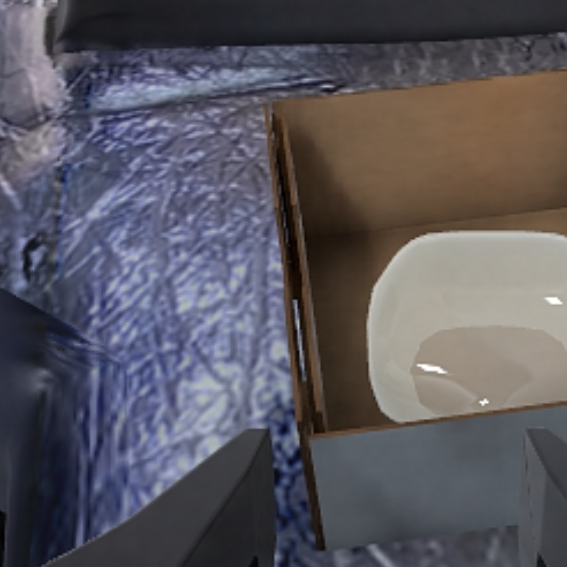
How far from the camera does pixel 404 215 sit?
0.197 metres

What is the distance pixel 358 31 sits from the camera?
9.38 inches

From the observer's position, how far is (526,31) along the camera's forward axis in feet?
0.767

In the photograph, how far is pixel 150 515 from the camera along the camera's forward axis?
86 millimetres

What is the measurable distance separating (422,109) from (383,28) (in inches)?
2.42

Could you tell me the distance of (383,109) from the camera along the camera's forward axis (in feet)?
0.596

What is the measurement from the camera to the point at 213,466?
0.100 meters

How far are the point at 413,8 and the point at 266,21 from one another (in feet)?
0.107

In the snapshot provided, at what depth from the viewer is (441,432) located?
133 millimetres

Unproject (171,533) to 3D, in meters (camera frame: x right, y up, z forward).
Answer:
(-0.008, -0.019, 0.082)

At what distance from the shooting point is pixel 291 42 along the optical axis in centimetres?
24.0

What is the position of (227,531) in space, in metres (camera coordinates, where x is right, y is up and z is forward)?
(-0.005, -0.021, 0.090)

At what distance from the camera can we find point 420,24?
0.776 ft

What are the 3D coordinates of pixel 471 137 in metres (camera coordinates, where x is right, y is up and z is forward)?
(0.033, 0.025, 0.186)

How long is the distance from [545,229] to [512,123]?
2.2 cm
